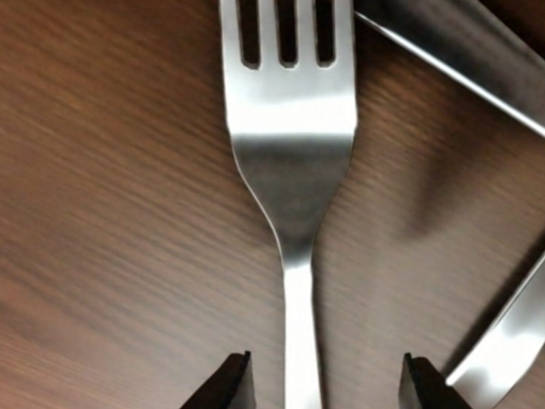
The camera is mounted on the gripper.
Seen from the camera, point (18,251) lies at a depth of 12.2 centimeters.
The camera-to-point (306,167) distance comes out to 10.3 centimeters.
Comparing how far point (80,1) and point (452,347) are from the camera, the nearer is point (80,1).
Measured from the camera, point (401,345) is 12.5 centimeters away.
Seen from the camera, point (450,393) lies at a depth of 7.6 centimeters.
